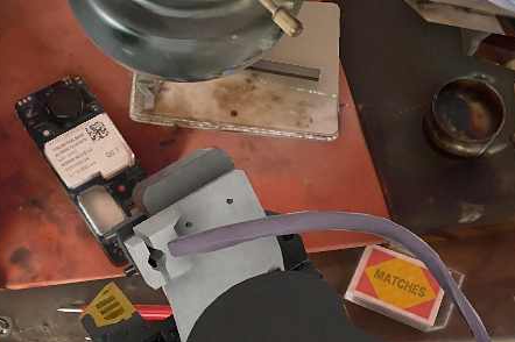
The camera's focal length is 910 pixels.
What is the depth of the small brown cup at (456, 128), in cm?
50.2
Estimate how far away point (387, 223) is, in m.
0.33
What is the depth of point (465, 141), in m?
0.51
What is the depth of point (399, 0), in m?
0.57
